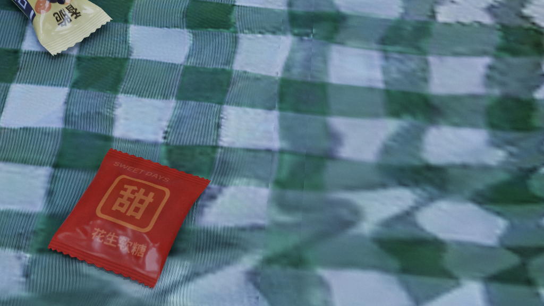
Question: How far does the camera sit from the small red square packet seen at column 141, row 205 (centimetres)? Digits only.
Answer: 63.6

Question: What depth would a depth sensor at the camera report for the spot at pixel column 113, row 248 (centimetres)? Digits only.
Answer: 62.4

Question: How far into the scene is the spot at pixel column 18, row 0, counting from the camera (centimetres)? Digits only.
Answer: 72.1

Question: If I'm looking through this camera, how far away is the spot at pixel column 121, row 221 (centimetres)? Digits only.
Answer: 62.9

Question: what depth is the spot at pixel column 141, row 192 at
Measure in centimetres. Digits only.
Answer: 64.1

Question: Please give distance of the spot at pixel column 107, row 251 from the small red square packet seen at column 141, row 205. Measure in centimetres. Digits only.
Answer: 2.9

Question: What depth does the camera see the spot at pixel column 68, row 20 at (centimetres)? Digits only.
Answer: 71.5

